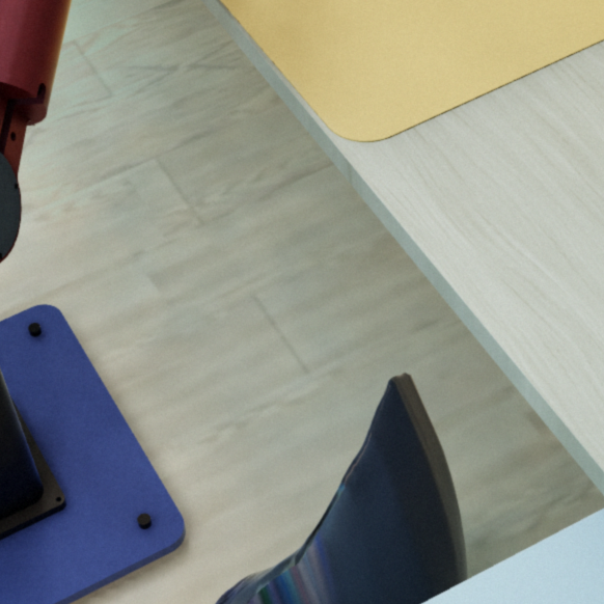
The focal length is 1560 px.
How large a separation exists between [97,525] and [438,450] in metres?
0.516

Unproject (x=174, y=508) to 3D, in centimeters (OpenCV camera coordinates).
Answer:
(-15.0, 24.3, 183.7)

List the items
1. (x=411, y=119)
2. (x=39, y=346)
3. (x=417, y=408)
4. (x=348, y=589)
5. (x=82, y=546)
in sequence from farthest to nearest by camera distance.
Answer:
(x=39, y=346), (x=82, y=546), (x=417, y=408), (x=348, y=589), (x=411, y=119)

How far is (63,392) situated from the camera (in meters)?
1.956

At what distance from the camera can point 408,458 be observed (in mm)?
1426

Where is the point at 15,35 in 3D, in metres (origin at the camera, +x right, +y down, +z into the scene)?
(-0.181, -0.168, 0.982)

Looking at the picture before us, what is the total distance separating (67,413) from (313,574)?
2.177 ft

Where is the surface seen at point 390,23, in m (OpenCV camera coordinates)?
(0.073, -0.231, 1.291)

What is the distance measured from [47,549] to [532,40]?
2.904ft

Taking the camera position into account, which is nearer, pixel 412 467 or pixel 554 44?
pixel 554 44

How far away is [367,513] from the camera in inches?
54.34

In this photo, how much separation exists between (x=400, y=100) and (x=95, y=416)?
829 mm

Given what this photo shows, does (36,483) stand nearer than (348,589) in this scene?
No

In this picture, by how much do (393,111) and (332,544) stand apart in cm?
39.0

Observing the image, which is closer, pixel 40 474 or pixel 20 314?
pixel 40 474

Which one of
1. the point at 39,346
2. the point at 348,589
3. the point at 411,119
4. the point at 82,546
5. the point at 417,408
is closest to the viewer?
the point at 411,119

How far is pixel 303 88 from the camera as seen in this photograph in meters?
1.248

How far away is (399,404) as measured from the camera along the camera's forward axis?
4.710ft

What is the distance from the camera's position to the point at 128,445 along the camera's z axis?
189.8 cm

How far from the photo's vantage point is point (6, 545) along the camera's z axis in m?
1.820

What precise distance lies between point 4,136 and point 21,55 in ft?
0.173

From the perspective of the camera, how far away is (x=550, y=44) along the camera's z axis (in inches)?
49.68

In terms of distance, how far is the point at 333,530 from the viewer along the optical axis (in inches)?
53.71
